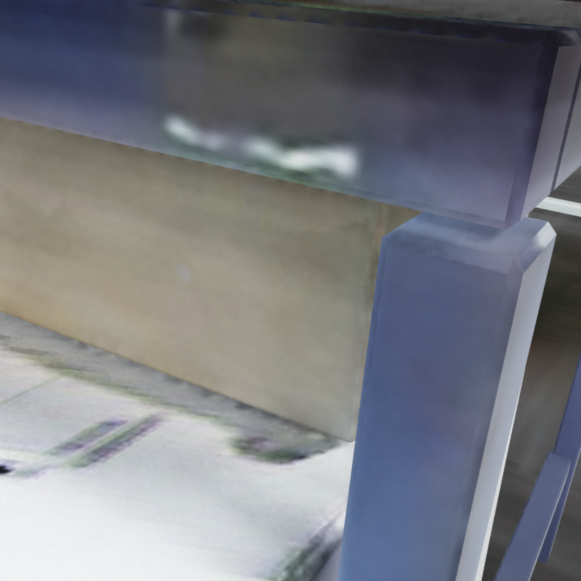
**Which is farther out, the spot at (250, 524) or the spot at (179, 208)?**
spot at (179, 208)

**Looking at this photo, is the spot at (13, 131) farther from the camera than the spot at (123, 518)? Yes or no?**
yes

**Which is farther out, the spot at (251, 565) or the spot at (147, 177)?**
spot at (147, 177)

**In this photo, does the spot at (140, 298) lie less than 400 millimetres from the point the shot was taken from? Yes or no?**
yes

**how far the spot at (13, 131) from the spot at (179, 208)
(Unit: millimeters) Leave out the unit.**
109

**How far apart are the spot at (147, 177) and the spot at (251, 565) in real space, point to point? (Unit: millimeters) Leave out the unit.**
170

